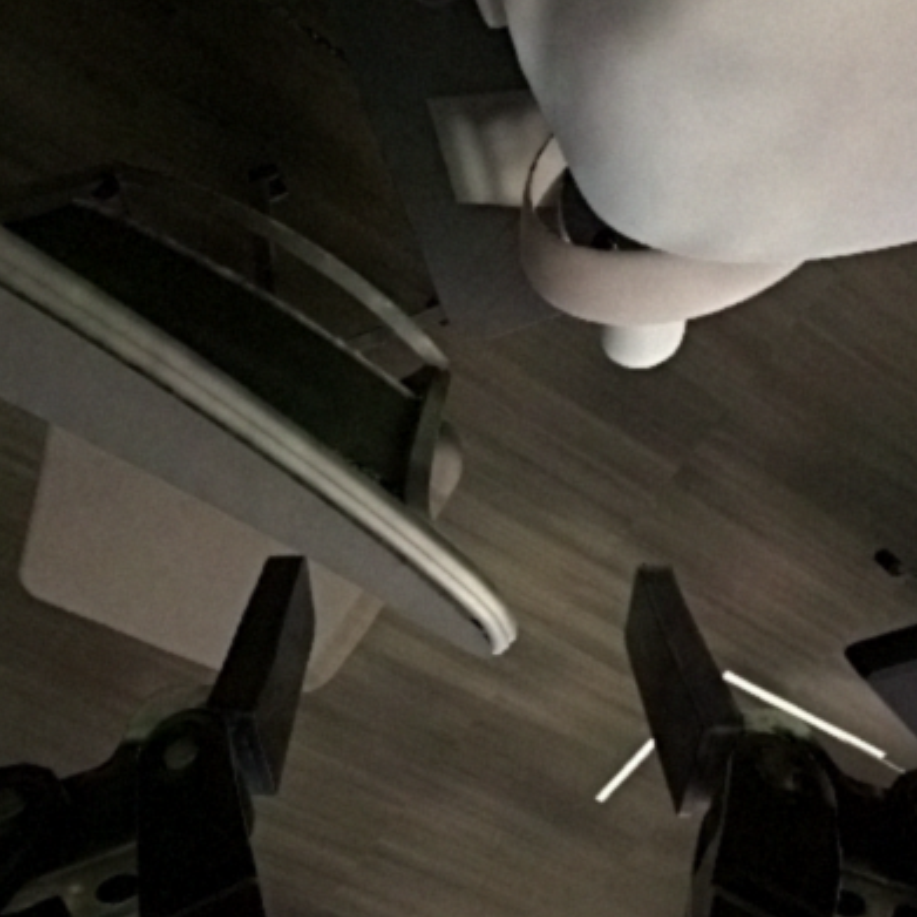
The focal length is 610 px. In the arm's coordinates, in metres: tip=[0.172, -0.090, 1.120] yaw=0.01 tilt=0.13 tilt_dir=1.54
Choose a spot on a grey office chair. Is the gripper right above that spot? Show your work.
Grey office chair: at (127, 327)
Spot straight below the gripper: (476, 247)
Error right in the picture ~ -0.079 m
Error up in the picture ~ 0.050 m, ignoring height (the point only appears below the landing spot because of the viewpoint)
Picture right, in the arm's axes = (cos(yaw), sin(yaw)) = (cos(0.01), sin(0.01)) = (1.000, 0.010)
Picture up, in the arm's axes = (-sin(yaw), cos(yaw)) = (-0.010, 1.000)
Move = error right * picture right + error up * picture up = -0.079 * (1.000, 0.010) + 0.050 * (-0.010, 1.000) = (-0.080, 0.049) m
New position = tip + move = (0.172, -0.090) + (-0.080, 0.049) = (0.092, -0.041) m
Distance to move = sqrt((-0.080)**2 + 0.049**2) = 0.094 m
Lined up (within 0.02 m)? 0.094 >= 0.02, so no
